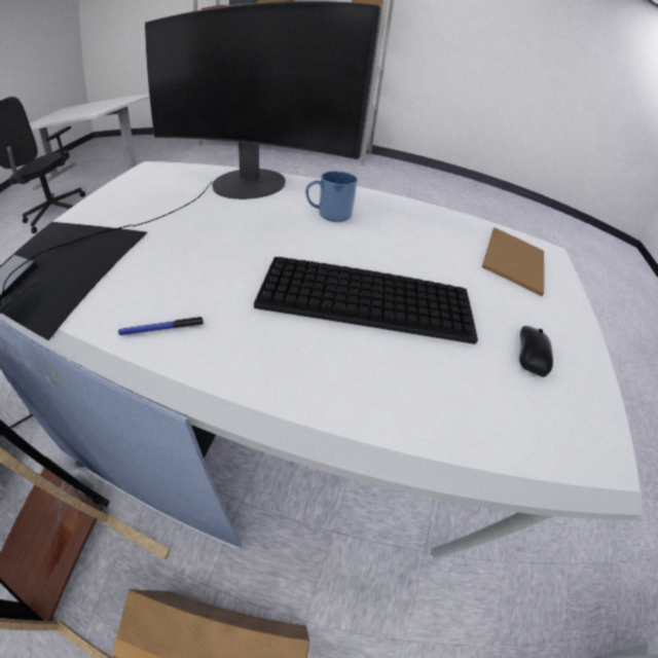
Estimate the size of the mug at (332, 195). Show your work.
Physical span ~ 11.0 cm
Opposite edges: (305, 192), (355, 199)
Span in the image = sqrt((355 - 305)**2 + (199 - 192)**2) = 50 px
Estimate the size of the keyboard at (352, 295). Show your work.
Physical span ~ 35.2 cm
Opposite edges: (263, 281), (472, 315)
Span in the image = sqrt((472 - 263)**2 + (315 - 281)**2) = 212 px
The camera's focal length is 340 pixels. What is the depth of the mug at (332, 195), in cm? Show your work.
Depth = focal length * physical span / span in the image = 340 * 11.0 / 50 = 74.8 cm
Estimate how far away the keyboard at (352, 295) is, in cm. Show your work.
Depth = focal length * physical span / span in the image = 340 * 35.2 / 212 = 56.5 cm
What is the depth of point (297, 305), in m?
0.521
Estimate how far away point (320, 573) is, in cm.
82.6
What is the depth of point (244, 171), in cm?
82.0
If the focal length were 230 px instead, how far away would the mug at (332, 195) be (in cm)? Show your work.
Depth = focal length * physical span / span in the image = 230 * 11.0 / 50 = 50.6 cm
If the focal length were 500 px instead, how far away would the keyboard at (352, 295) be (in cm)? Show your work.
Depth = focal length * physical span / span in the image = 500 * 35.2 / 212 = 83.0 cm
